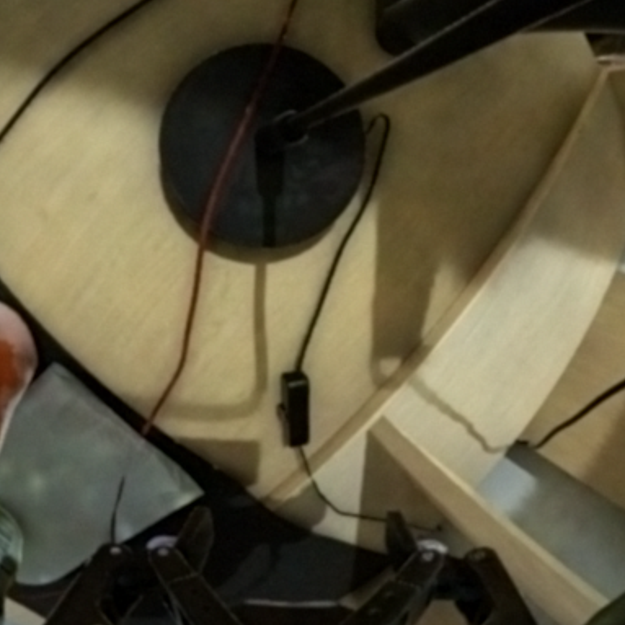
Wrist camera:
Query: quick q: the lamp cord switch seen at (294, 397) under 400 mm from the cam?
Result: yes
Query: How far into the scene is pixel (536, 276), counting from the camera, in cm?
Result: 29.5 cm
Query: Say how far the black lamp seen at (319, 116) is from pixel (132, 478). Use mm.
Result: 255 mm
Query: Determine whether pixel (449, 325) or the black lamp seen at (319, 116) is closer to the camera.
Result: the black lamp seen at (319, 116)
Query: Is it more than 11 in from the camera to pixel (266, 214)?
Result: no
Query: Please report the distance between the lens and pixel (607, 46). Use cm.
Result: 65.3 cm
